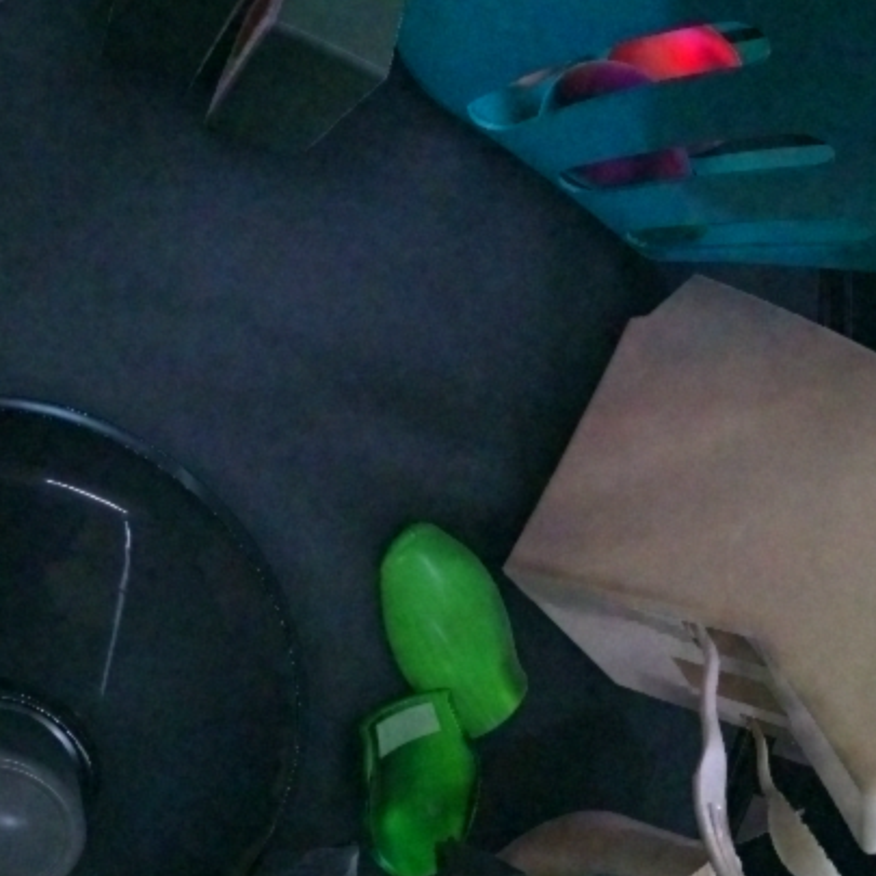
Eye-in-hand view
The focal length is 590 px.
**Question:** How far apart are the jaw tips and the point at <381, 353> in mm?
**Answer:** Around 110 millimeters to the point at <381, 353>.

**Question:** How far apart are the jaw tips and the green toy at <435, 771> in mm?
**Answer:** Around 24 millimeters to the green toy at <435, 771>.

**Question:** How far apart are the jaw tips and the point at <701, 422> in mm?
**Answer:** Around 118 millimeters to the point at <701, 422>.

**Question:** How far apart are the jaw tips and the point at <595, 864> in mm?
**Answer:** Around 60 millimeters to the point at <595, 864>.

